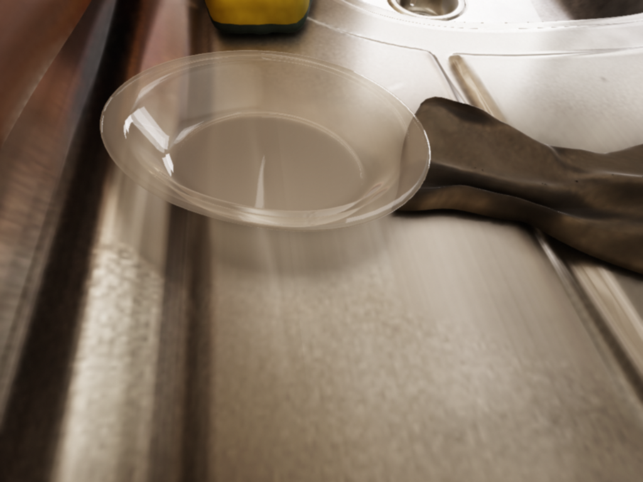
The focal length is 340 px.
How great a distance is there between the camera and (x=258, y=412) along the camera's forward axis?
99 millimetres

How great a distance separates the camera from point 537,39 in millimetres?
212

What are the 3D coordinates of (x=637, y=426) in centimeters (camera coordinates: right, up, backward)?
(9.4, -5.5, -10.0)

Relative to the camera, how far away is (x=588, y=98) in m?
0.178

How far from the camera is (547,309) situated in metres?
0.118

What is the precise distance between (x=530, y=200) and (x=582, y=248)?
0.082 feet

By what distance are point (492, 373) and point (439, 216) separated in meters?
0.060

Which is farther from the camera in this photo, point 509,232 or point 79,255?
point 509,232

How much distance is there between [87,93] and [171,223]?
72 millimetres

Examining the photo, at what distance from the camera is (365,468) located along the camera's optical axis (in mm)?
93

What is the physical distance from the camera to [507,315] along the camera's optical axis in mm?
117

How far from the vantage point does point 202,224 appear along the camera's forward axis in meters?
0.134

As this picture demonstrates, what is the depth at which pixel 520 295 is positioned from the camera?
0.120 meters

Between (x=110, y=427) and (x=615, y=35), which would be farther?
(x=615, y=35)

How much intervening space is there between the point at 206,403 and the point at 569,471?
105mm

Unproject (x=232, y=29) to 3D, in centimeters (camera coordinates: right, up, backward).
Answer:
(-5.0, 12.0, -19.2)

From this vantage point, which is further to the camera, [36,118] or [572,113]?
[572,113]

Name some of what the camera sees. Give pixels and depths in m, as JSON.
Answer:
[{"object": "small clear plastic bowl", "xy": [199, 121], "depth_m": 0.156}]
